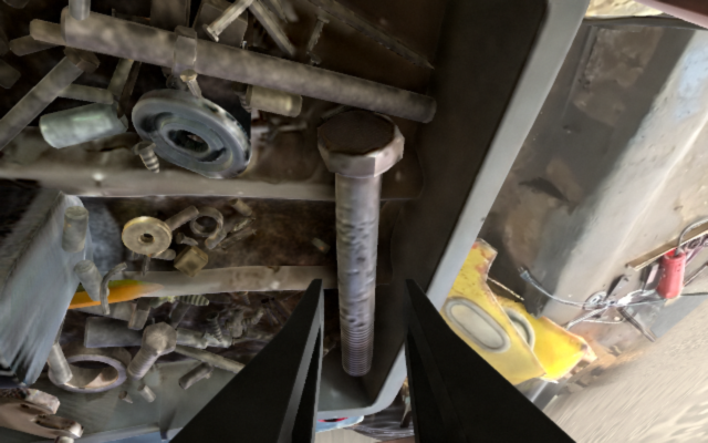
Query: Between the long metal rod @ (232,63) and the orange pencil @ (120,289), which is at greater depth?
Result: The orange pencil, I'd say.
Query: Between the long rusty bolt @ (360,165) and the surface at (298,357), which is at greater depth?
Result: The long rusty bolt @ (360,165), I'd say.
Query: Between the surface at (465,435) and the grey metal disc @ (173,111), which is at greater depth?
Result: The grey metal disc @ (173,111), I'd say.
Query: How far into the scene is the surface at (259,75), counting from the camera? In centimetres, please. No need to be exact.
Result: 12 centimetres, roughly.
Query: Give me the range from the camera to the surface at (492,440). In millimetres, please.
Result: 75 millimetres or so.
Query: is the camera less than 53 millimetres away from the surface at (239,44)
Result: nope
